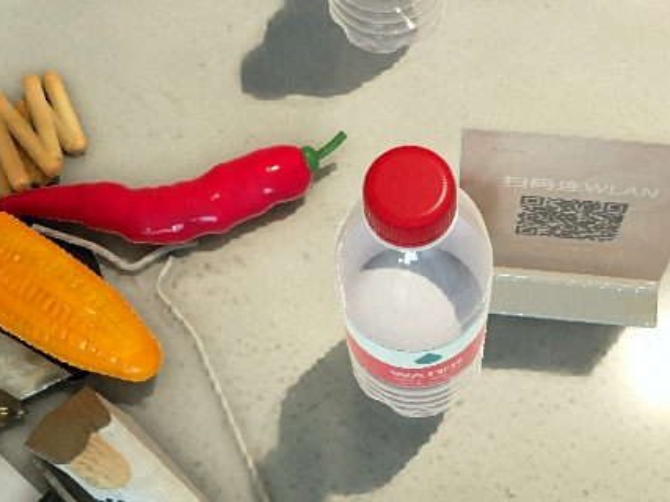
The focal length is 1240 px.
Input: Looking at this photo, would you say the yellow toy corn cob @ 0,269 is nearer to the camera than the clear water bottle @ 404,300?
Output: no
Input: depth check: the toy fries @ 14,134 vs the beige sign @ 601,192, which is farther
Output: the toy fries
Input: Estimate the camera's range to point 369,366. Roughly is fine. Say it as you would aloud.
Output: fifty-three centimetres
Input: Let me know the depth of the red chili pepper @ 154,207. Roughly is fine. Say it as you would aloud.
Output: sixty centimetres
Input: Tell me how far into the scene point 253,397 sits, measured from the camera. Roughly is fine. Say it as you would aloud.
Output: sixty centimetres
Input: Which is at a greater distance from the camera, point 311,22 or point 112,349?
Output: point 311,22
